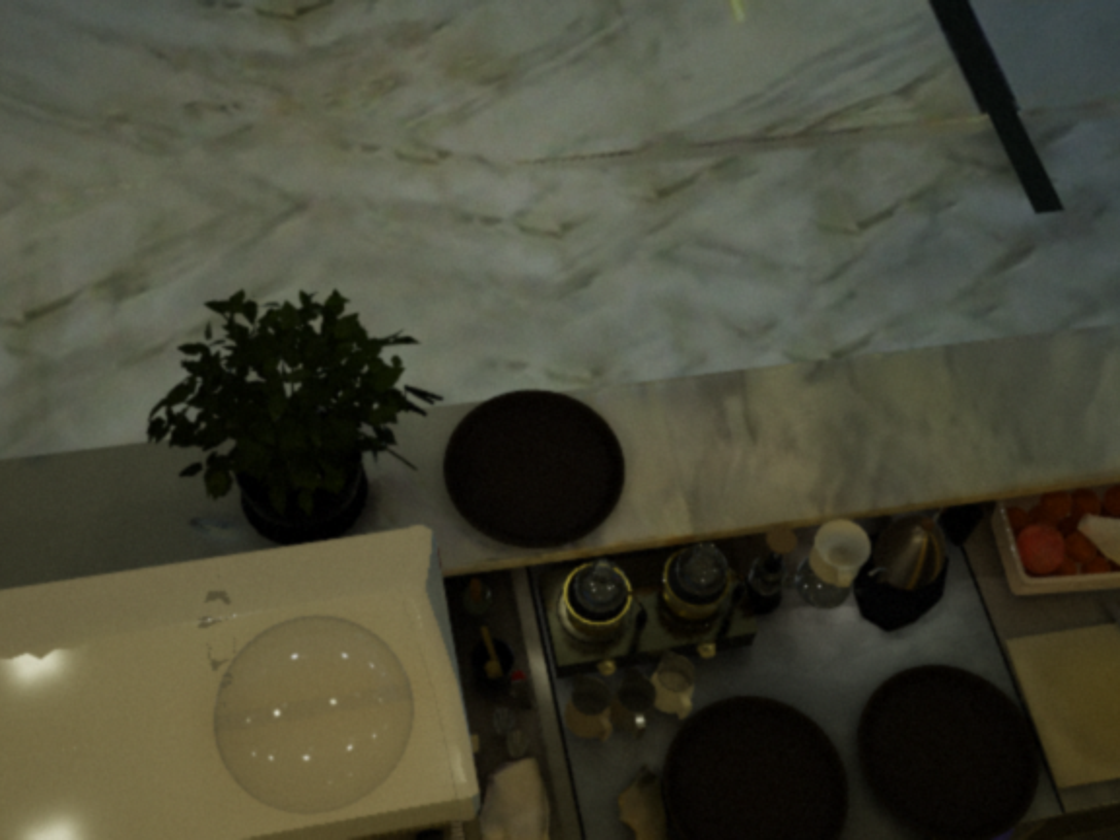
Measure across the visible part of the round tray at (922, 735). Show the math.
Real size ≈ 34.8 cm
Edges: (857, 752), (1037, 752)
Size in the image = 1037 − 857 = 180 px
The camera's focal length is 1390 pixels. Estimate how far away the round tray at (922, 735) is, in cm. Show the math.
Distance = focal length × real size ÷ size in the image = 1390 × 34.8 ÷ 180 = 268.7 cm
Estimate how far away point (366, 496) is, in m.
2.603
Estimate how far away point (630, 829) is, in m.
2.551
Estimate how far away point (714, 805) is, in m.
2.579
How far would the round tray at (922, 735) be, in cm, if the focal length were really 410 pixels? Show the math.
Distance = focal length × real size ÷ size in the image = 410 × 34.8 ÷ 180 = 79.3 cm
